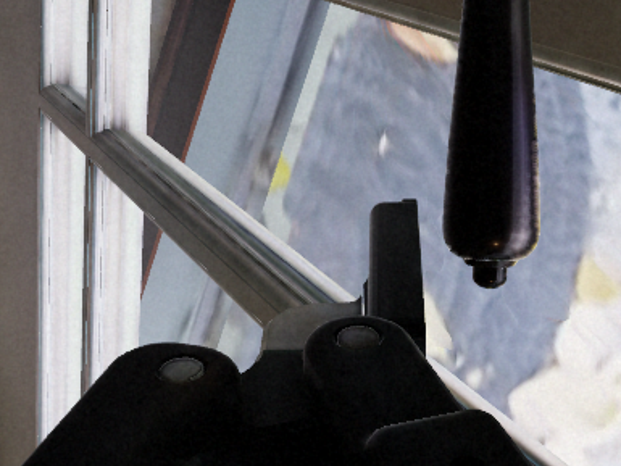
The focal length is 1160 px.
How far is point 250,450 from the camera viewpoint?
119mm

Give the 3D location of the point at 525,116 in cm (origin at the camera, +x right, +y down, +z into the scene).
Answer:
(4.4, -2.4, 23.9)

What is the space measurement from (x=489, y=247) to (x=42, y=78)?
0.721m

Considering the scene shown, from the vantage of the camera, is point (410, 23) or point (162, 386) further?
point (410, 23)

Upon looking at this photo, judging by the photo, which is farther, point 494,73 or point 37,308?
point 37,308

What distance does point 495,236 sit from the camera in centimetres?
23.8

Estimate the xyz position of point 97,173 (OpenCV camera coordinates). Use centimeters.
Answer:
(-14.3, -4.0, 78.5)

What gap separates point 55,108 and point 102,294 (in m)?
0.151

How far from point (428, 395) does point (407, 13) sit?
294 millimetres

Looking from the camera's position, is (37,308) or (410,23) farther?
(37,308)

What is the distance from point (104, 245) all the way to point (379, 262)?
670 mm

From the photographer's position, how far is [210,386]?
117 millimetres

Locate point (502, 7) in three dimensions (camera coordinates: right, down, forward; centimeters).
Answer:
(3.9, -4.6, 23.7)

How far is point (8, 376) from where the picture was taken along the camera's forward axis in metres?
1.101

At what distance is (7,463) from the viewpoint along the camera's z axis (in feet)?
3.730

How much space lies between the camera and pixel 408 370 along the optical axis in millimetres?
117

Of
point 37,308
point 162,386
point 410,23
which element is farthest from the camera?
point 37,308

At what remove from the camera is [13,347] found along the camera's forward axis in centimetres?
107.0

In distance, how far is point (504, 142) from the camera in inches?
9.34

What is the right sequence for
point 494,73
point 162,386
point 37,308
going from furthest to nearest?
point 37,308
point 494,73
point 162,386

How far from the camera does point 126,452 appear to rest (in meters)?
0.107

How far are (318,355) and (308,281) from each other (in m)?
0.402
